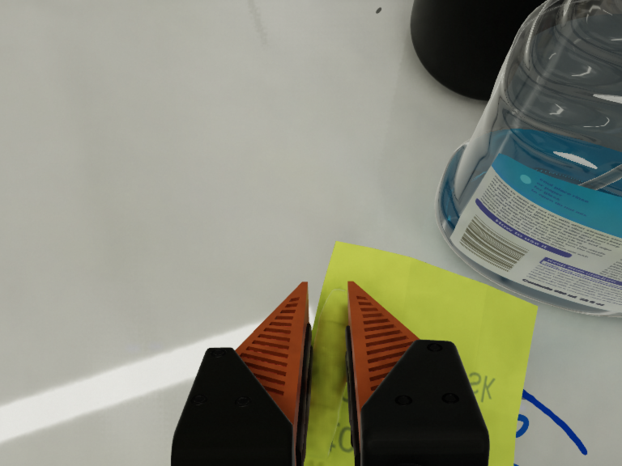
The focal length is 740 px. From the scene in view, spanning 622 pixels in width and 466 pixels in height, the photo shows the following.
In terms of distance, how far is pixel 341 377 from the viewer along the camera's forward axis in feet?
0.631

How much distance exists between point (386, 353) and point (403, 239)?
0.557ft

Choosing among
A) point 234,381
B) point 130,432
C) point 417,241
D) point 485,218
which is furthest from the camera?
point 417,241

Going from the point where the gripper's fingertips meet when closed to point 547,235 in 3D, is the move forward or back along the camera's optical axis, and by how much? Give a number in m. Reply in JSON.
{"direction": "forward", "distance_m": 0.050}

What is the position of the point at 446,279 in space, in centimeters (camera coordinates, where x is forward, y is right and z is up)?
(22.8, 4.2, -1.4)

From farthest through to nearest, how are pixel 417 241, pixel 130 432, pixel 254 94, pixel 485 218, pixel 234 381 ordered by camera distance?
pixel 254 94 > pixel 417 241 > pixel 130 432 > pixel 485 218 > pixel 234 381

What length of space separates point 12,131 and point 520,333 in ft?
0.806

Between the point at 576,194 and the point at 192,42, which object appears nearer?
the point at 576,194

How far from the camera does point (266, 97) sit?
1.157ft

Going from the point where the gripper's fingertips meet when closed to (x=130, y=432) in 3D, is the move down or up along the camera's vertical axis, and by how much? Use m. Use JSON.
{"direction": "down", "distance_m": 0.055}

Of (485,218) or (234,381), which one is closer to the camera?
(234,381)

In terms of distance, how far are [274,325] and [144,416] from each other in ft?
0.510

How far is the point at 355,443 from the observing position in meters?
0.153

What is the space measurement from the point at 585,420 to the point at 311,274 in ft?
0.428

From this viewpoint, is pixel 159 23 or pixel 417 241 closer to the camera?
pixel 417 241

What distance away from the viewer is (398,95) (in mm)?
352

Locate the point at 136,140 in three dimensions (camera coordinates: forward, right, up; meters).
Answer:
(0.347, -0.081, 0.043)

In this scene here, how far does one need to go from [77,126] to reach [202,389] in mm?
234

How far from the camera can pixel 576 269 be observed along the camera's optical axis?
0.268 m

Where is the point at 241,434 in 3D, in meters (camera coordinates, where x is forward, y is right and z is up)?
(0.135, -0.013, -0.037)

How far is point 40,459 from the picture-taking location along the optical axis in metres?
0.306

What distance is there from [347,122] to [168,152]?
0.084 metres

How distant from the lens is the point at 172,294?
1.068ft

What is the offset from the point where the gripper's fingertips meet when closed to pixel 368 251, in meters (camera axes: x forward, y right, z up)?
(0.020, 0.012, 0.022)

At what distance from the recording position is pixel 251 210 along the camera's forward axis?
1.103 ft

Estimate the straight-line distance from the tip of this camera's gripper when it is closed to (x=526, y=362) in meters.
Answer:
0.084

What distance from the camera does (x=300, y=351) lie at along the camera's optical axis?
0.549ft
